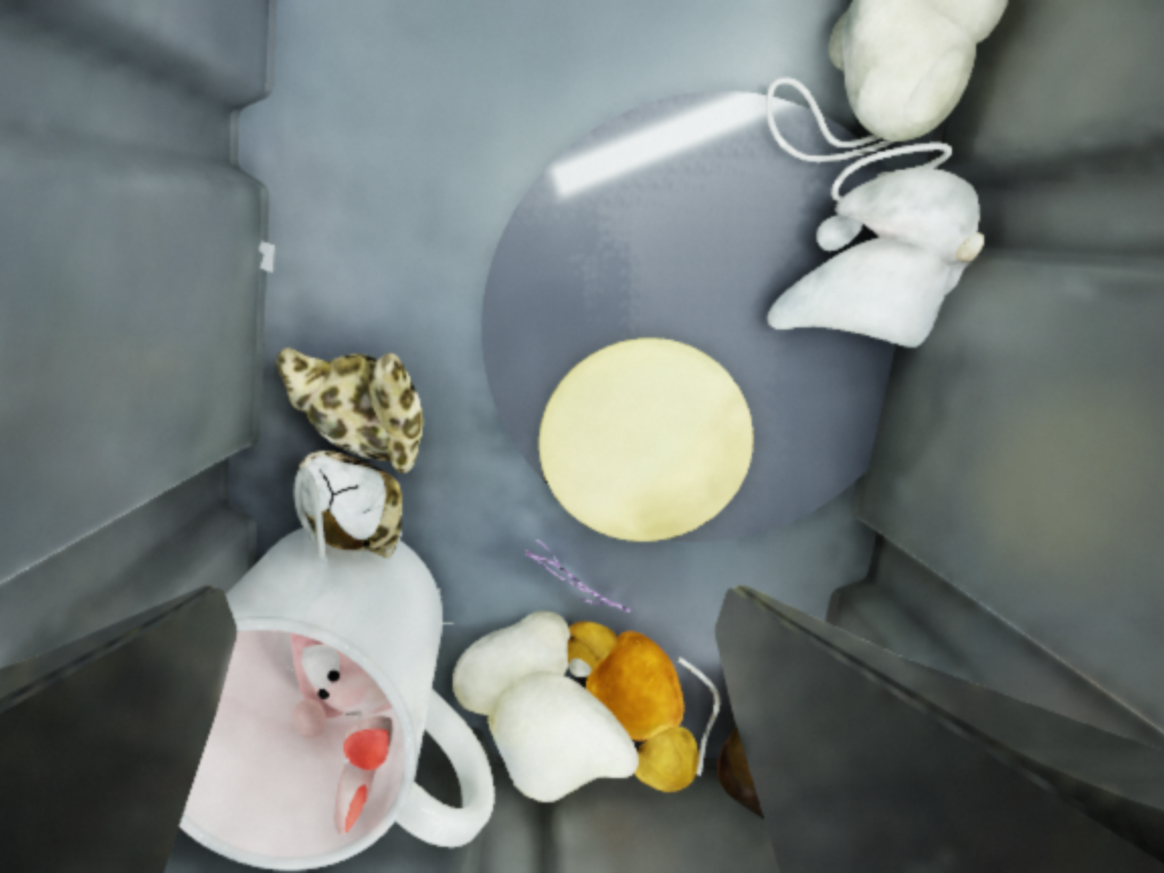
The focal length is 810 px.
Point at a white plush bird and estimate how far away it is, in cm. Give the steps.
Position in the image: (890, 273)
Endpoints: (826, 218), (955, 284)
Size in pixels = √((955 - 826)² + (284 - 218)²) = 145 px
True size ≈ 4.2 cm
Depth = focal length × true size / size in pixels = 810 × 4.2 / 145 = 23.5 cm
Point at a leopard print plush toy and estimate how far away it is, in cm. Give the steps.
Position in the image: (362, 409)
Endpoints: (345, 449), (351, 355)
Size in pixels = √((351 - 345)² + (449 - 355)²) = 94 px
True size ≈ 3.1 cm
Depth = focal length × true size / size in pixels = 810 × 3.1 / 94 = 26.7 cm
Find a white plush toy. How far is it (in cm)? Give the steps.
Position in the image: (552, 720)
Endpoints: (495, 632), (581, 785)
Size in pixels = √((581 - 495)² + (785 - 632)²) = 176 px
True size ≈ 6.0 cm
Depth = focal length × true size / size in pixels = 810 × 6.0 / 176 = 27.6 cm
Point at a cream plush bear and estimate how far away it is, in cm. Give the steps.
Position in the image: (922, 85)
Endpoints: (838, 18), (943, 120)
Size in pixels = √((943 - 838)² + (120 - 18)²) = 146 px
True size ≈ 4.3 cm
Depth = focal length × true size / size in pixels = 810 × 4.3 / 146 = 23.9 cm
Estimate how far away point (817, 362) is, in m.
0.274
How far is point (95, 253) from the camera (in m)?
0.182
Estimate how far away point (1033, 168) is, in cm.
22.3
